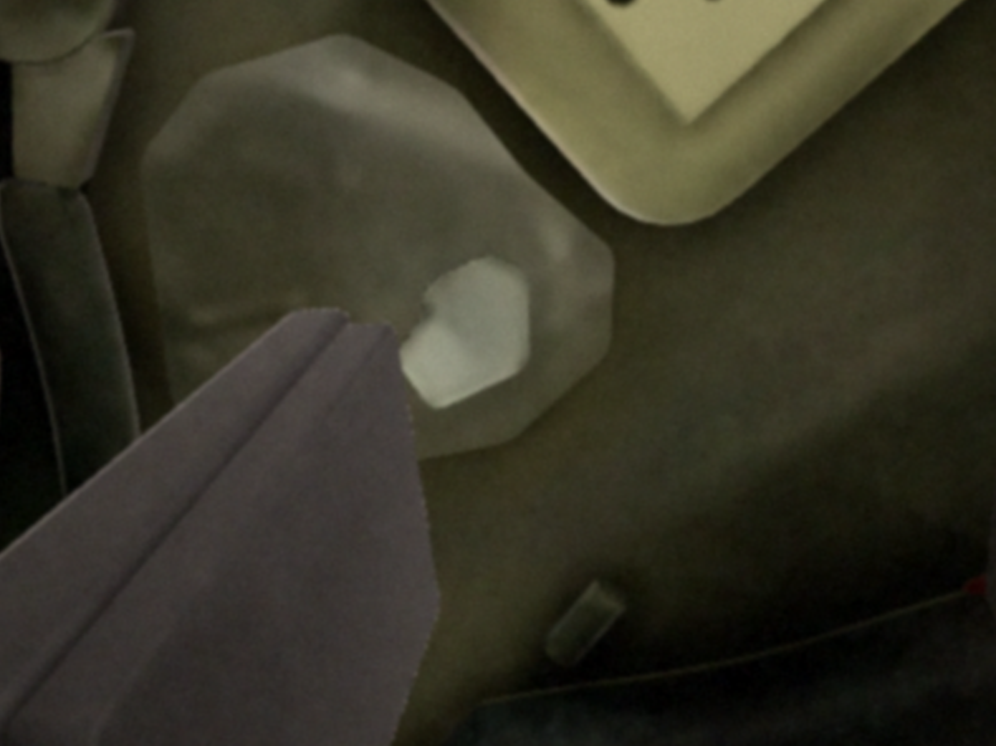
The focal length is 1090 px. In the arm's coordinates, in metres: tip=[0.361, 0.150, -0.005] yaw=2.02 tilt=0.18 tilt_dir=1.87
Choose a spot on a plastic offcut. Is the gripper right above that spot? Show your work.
Plastic offcut: at (580, 625)
Spot straight below the gripper: (583, 164)
Offset right in the picture ~ -0.006 m
Offset up in the picture ~ -0.089 m
Picture right, in the arm's axes = (cos(yaw), sin(yaw)) = (cos(2.02), sin(2.02)) = (-0.434, 0.901)
Picture up, in the arm's axes = (-sin(yaw), cos(yaw)) = (-0.901, -0.434)
Move = offset right * picture right + offset up * picture up = -0.006 * (-0.434, 0.901) + (-0.089) * (-0.901, -0.434) = (0.083, 0.033) m
Goal = tip + move = (0.361, 0.150) + (0.083, 0.033) = (0.444, 0.183) m
Distance to move = sqrt(0.083**2 + 0.033**2) = 0.089 m
Lined up (within 0.02 m)? 0.089 >= 0.02, so no
